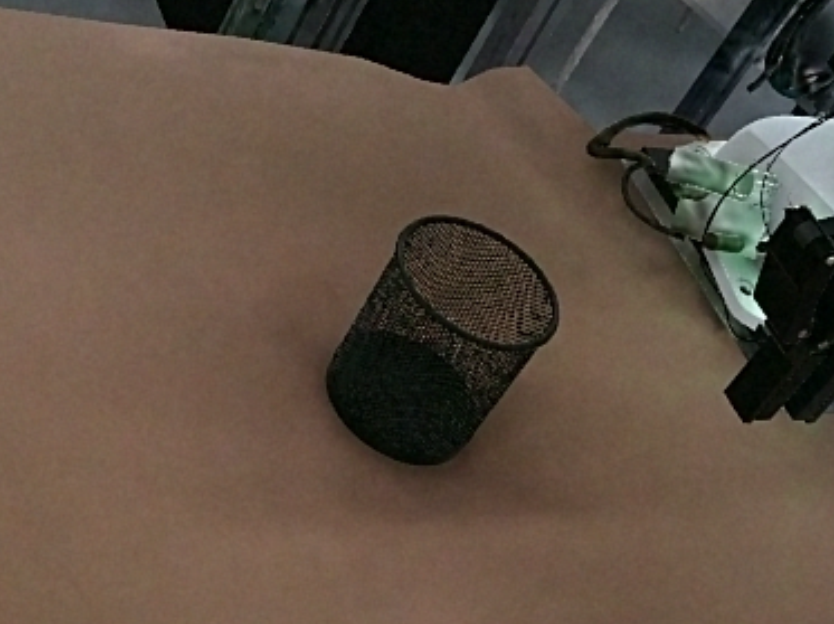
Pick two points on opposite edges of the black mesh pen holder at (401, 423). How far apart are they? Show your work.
Physical span ≈ 8.1 cm
Edges: (373, 290), (502, 393)
Span in pixels = √((502 − 373)² + (393 − 290)²) = 165 px
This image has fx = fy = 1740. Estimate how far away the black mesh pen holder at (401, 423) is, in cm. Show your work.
Distance = focal length × physical span ÷ span in pixels = 1740 × 8.1 ÷ 165 = 85.4 cm
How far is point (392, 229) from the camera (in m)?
1.025
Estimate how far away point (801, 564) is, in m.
0.944
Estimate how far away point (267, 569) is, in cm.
79.2
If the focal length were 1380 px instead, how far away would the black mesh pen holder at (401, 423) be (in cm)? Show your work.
Distance = focal length × physical span ÷ span in pixels = 1380 × 8.1 ÷ 165 = 67.7 cm
